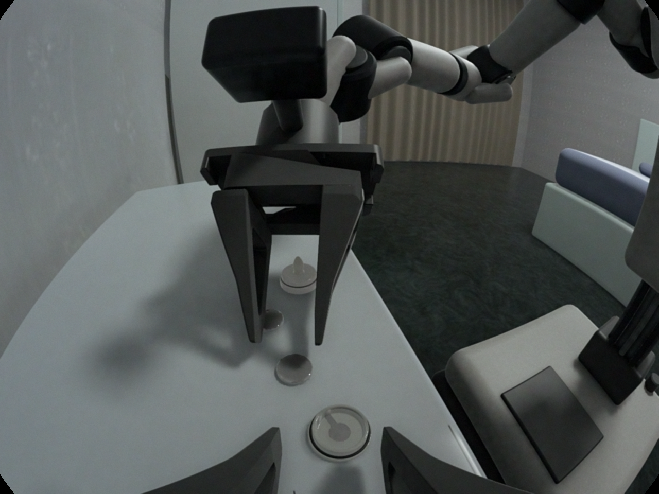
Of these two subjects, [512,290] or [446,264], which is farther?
[446,264]

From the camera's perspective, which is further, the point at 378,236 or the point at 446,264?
the point at 378,236

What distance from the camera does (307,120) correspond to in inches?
5.97

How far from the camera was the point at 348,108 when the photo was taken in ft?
0.649

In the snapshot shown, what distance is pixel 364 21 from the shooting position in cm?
18.9

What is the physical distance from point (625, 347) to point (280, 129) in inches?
25.18

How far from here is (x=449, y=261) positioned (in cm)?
107.5

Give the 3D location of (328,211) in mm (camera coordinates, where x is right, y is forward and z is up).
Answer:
(-1, 128, 16)

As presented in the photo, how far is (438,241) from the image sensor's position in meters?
1.225

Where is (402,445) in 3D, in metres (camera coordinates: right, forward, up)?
(0.022, 0.067, -0.061)

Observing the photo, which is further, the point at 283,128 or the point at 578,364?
the point at 578,364

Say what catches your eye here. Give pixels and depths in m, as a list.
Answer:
- knobbed off-white disc (297, 272): 0.202 m
- plain grey disc (293, 371): 0.136 m

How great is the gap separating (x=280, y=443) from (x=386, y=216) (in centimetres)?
142.5

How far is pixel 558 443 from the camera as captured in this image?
0.812 ft

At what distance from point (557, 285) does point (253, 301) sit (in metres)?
1.286

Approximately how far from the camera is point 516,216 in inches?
60.32

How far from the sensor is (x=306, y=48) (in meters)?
0.068

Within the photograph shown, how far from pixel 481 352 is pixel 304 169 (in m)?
0.497
